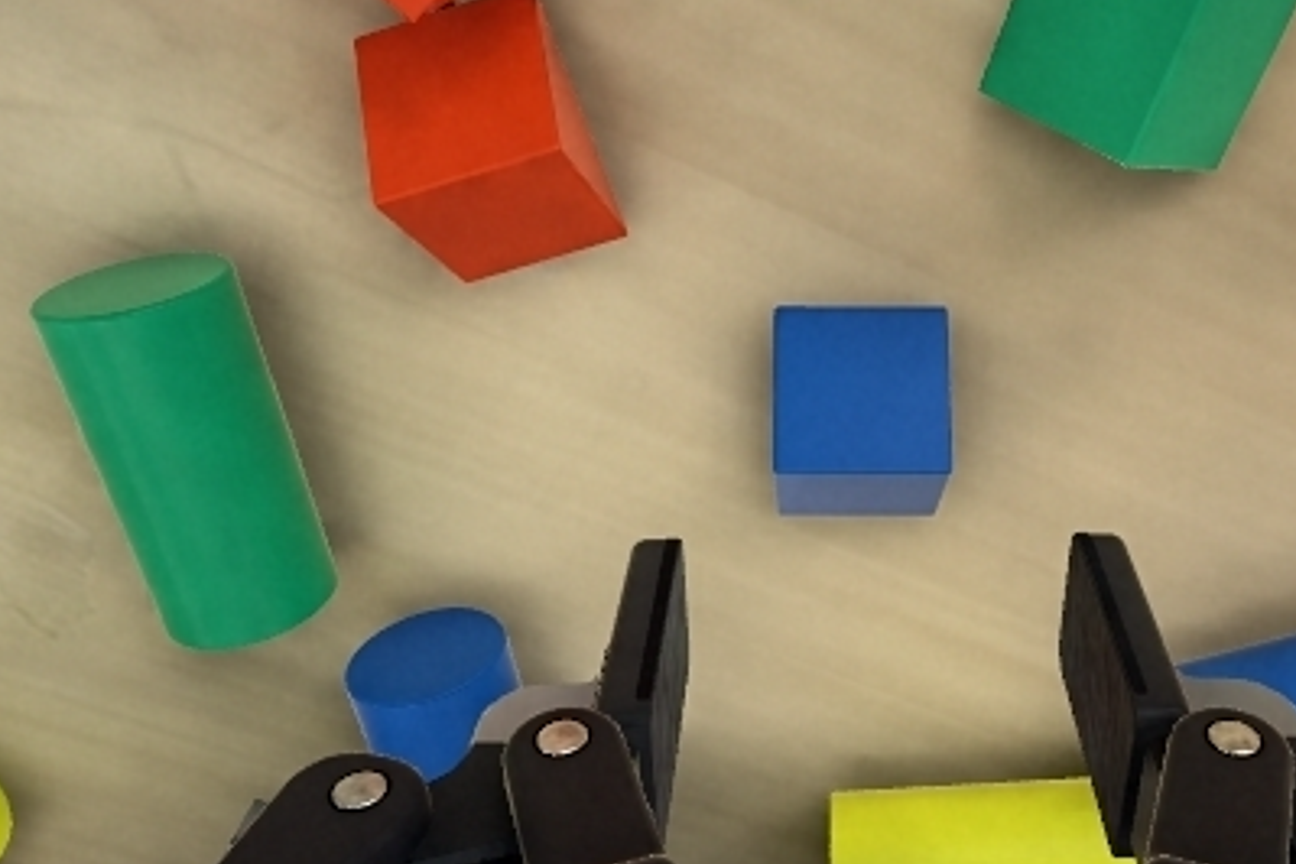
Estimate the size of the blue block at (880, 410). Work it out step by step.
Real span ~ 2.9 cm
Edges: (773, 410), (951, 410)
Apparent span = 951 - 773 = 178 px
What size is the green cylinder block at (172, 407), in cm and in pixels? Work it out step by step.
Real span ~ 6.5 cm
Edges: (123, 263), (253, 642)
Apparent span = sqrt((253 - 123)**2 + (642 - 263)**2) = 401 px
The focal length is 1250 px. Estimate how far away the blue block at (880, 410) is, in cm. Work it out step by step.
Distance = focal length * real span / apparent span = 1250 * 2.9 / 178 = 20.4 cm
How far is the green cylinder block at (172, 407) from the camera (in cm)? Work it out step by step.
Distance = focal length * real span / apparent span = 1250 * 6.5 / 401 = 20.3 cm
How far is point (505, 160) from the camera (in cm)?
17.8
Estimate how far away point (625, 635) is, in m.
0.143
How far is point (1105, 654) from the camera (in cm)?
14.4
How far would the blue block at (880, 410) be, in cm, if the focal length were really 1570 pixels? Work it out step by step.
Distance = focal length * real span / apparent span = 1570 * 2.9 / 178 = 25.6 cm
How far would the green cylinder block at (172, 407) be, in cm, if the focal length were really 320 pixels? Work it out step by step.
Distance = focal length * real span / apparent span = 320 * 6.5 / 401 = 5.2 cm
